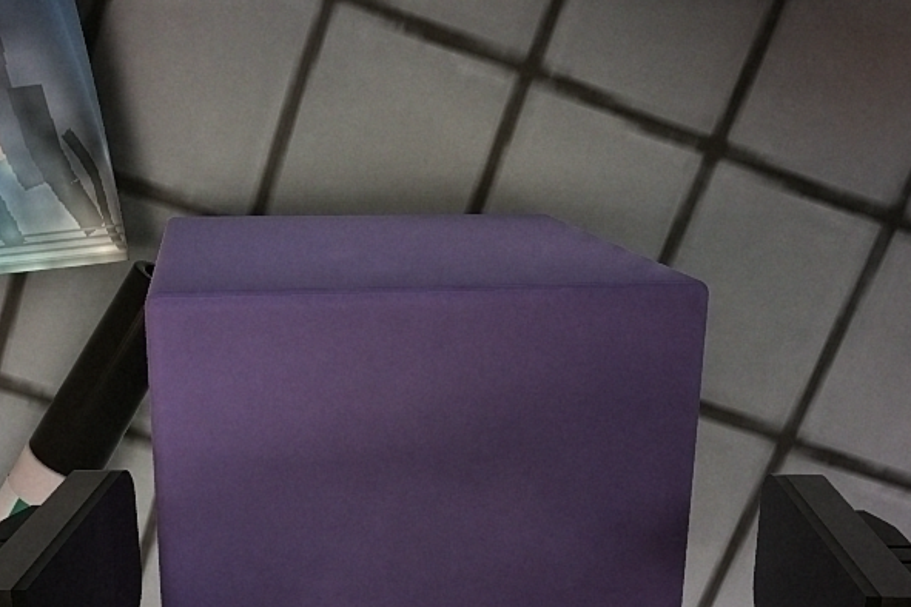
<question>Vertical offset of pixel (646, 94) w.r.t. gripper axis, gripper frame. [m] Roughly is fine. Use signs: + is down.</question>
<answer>-0.06</answer>
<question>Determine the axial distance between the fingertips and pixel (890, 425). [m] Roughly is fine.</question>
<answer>0.06</answer>
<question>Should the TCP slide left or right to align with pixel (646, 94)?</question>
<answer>right</answer>
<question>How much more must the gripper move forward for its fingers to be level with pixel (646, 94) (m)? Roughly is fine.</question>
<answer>0.06</answer>
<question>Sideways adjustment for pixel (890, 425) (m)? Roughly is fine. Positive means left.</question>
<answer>-0.09</answer>
